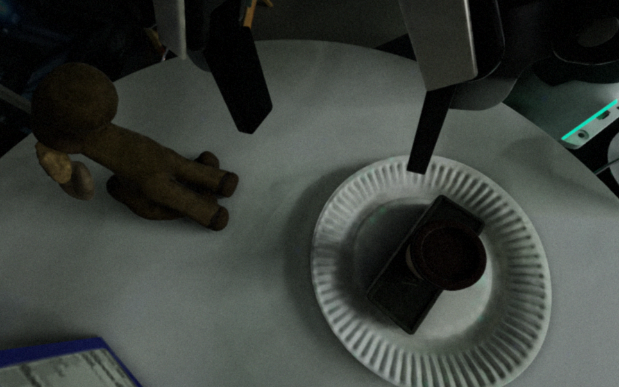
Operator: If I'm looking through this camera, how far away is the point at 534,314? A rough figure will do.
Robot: It's about 22 cm away.
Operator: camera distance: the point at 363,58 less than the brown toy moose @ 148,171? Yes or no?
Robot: no
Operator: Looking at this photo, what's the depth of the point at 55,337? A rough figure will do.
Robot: About 29 cm.
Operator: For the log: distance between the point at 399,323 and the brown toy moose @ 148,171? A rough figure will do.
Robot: 26 cm
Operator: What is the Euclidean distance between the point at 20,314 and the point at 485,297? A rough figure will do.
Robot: I get 51 cm.
